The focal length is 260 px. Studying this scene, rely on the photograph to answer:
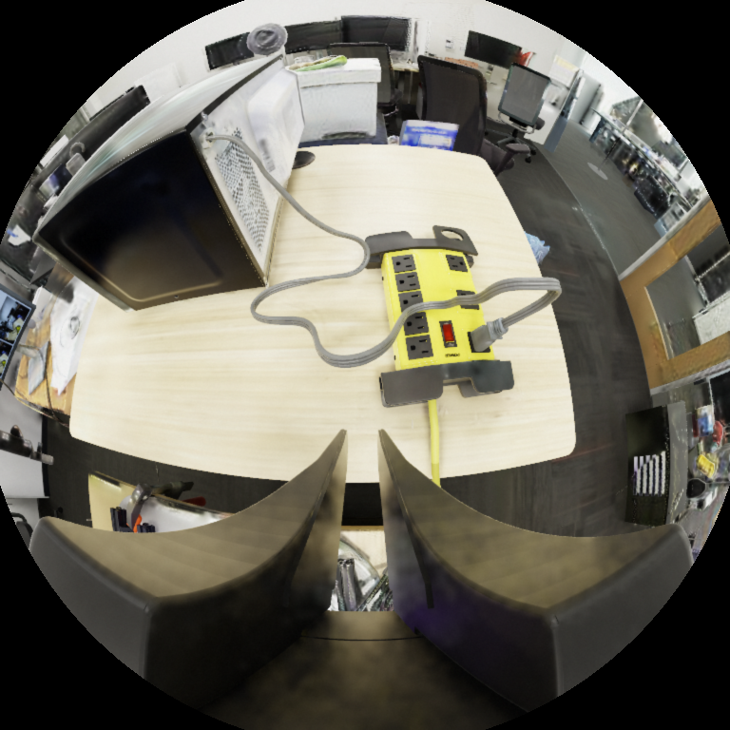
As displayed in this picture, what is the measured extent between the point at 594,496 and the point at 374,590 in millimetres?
1615

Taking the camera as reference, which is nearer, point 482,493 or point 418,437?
point 418,437

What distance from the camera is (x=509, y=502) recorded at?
1.02 m

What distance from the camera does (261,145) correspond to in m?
0.24

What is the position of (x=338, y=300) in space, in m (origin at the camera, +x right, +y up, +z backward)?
(-0.035, 0.087, -0.349)

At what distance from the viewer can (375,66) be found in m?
0.39

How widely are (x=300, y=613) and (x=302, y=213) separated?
27.8 centimetres

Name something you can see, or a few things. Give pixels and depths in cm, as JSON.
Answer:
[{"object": "grey cable", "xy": [356, 360], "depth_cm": 17.8}, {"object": "black microwave", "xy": [157, 217], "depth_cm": 17.7}, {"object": "yellow power cord", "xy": [435, 461], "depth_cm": 28.0}, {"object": "white box lid", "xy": [367, 73], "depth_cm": 38.3}]

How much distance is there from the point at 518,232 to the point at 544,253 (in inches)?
45.03

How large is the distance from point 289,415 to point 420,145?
1.18 m

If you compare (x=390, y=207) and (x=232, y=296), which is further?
(x=390, y=207)

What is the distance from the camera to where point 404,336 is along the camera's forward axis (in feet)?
0.96

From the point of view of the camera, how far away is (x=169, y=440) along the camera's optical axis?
29.2 cm

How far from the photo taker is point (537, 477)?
1046 millimetres

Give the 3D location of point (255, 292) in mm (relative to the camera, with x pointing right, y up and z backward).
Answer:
(-160, 106, -355)

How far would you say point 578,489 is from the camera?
1009mm

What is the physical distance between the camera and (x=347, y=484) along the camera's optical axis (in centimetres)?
106.3

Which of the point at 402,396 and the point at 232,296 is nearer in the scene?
the point at 402,396
